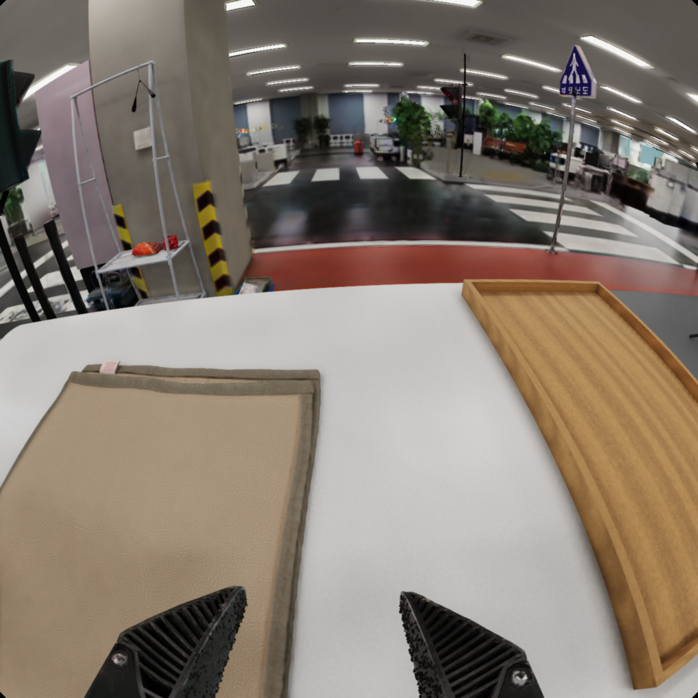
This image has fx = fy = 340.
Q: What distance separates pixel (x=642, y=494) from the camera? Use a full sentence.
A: Pixel (x=642, y=494) is at a depth of 18.9 cm.
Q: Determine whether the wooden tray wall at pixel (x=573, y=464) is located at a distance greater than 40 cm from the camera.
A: no
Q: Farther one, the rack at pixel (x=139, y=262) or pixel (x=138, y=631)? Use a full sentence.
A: Of the rack at pixel (x=139, y=262) and pixel (x=138, y=631), the one sitting further away is the rack at pixel (x=139, y=262).
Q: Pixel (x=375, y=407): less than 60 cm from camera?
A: yes
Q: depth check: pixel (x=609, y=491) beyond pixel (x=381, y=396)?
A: no
